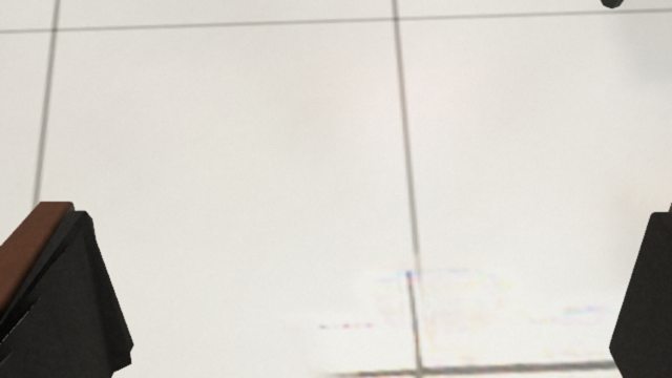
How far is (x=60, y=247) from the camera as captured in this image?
2.90 inches

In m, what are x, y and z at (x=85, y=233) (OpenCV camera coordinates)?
(-0.032, 0.006, 0.080)

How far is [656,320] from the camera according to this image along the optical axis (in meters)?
0.08

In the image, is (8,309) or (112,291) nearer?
(8,309)

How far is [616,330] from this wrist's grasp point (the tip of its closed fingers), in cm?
3.7

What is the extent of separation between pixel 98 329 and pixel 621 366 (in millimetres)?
73

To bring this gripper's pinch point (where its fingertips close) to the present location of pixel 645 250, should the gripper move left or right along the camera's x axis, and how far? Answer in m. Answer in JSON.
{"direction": "right", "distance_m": 0.036}

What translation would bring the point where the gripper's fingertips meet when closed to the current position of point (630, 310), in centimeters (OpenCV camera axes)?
(3.6, 0.3, -0.1)

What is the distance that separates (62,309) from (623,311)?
75 millimetres

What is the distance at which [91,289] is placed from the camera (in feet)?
0.27

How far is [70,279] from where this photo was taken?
0.246 feet

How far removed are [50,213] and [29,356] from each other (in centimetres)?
2.0

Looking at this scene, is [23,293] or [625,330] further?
[625,330]

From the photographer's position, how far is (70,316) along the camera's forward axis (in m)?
0.07

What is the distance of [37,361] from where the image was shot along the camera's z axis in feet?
0.22

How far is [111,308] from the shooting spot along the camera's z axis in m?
0.09

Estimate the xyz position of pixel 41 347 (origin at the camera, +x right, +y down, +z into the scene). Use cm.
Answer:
(-3.2, 1.7, 6.7)

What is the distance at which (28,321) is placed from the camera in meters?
0.06

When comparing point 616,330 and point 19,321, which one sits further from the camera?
point 616,330

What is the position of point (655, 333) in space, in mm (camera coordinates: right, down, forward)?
(41, 18, 80)

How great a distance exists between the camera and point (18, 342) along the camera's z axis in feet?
0.20

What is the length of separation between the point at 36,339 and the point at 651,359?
0.244ft
